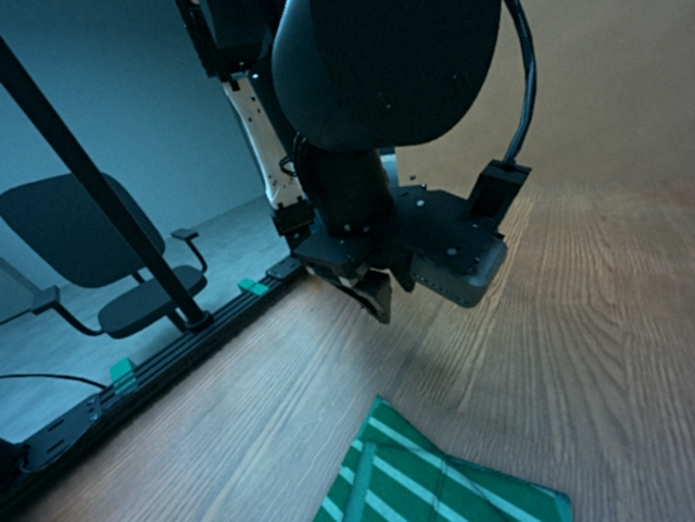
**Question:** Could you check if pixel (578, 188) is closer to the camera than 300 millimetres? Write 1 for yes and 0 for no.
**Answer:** 0

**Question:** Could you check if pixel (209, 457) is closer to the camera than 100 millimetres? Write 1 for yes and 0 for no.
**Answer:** 0

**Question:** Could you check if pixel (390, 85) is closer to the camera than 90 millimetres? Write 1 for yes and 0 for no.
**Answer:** 1

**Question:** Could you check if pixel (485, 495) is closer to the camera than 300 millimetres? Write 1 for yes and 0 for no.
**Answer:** 1

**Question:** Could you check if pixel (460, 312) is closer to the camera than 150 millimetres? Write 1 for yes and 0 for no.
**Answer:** 0

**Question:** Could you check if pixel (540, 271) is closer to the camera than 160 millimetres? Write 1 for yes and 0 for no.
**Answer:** 0

